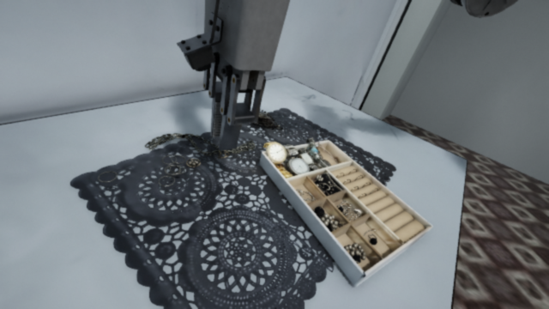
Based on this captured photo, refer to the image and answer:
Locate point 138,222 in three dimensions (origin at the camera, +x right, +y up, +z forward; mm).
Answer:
(-153, -77, 258)

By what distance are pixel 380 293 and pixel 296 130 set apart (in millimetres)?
345

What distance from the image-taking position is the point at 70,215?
25.0 cm

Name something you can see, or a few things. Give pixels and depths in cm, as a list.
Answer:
- jewelry organizer tray (384, 215): 32.5 cm
- link chain (175, 136): 40.3 cm
- gold watch (273, 154): 36.6 cm
- dark grey lace mat (191, 264): 23.3 cm
- round silver watch (296, 168): 36.9 cm

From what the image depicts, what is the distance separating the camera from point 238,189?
0.332 metres

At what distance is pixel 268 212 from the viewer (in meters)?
0.309

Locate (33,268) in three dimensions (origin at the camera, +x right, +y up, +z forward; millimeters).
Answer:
(-214, -101, 204)

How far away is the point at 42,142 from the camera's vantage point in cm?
32.7

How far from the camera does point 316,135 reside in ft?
1.699

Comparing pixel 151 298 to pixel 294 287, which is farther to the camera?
pixel 294 287

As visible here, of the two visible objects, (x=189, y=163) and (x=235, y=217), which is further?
(x=189, y=163)

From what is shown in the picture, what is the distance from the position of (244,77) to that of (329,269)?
0.744 ft

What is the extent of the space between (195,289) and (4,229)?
0.645ft

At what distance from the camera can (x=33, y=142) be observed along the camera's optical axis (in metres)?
0.324

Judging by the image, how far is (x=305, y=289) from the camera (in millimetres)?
237

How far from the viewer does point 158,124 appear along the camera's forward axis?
0.422 meters

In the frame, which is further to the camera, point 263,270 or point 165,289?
point 263,270

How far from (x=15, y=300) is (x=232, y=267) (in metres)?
0.173
